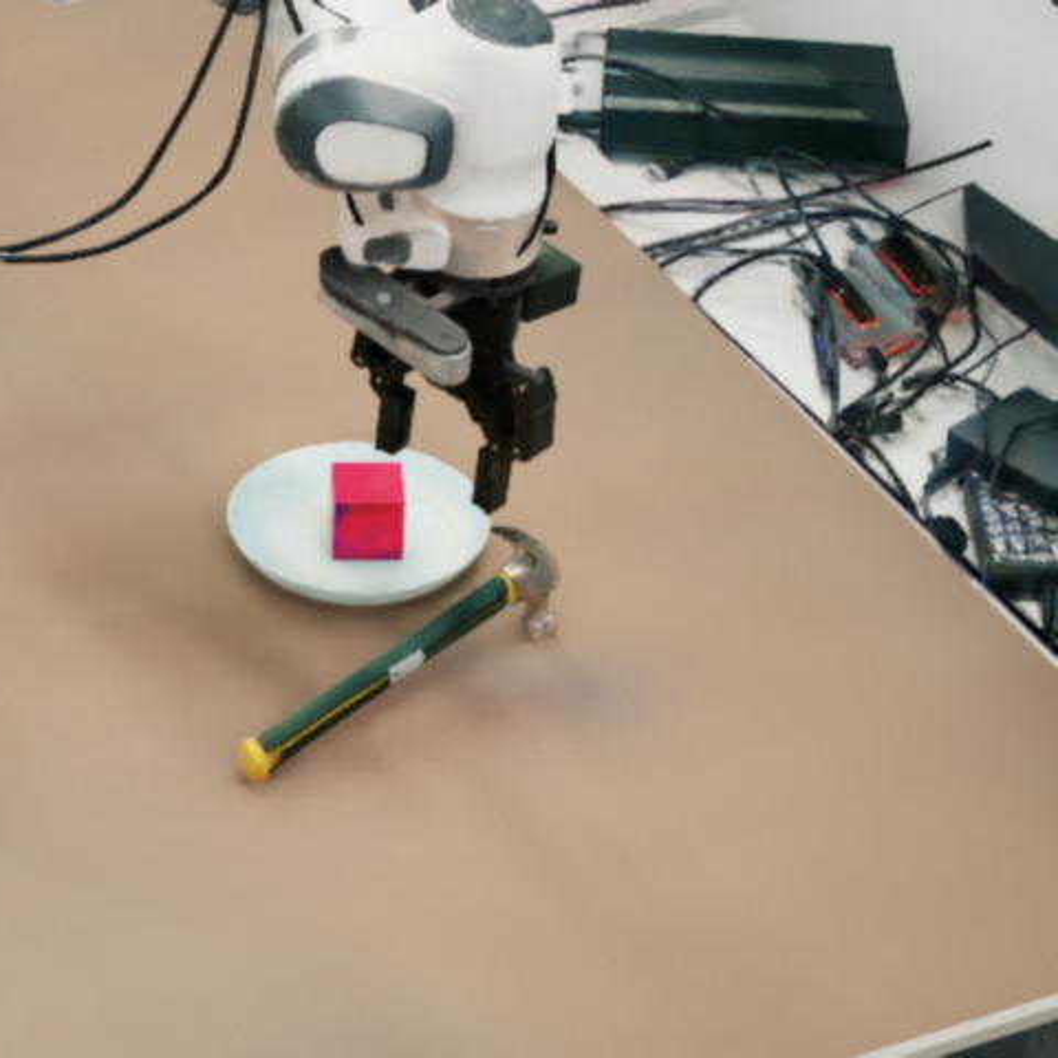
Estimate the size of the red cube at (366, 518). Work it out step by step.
Actual span ≈ 6.7 cm
Opposite edges: (366, 462), (366, 559)
Span in the image = 559 − 462 = 97 px
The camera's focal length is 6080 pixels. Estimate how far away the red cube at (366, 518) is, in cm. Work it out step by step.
Depth = focal length × actual span / span in the image = 6080 × 6.7 / 97 = 420.0 cm
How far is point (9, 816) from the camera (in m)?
3.971
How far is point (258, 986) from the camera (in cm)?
383.4
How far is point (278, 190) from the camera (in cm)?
461.7
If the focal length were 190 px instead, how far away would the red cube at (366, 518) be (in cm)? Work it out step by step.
Depth = focal length × actual span / span in the image = 190 × 6.7 / 97 = 13.1 cm
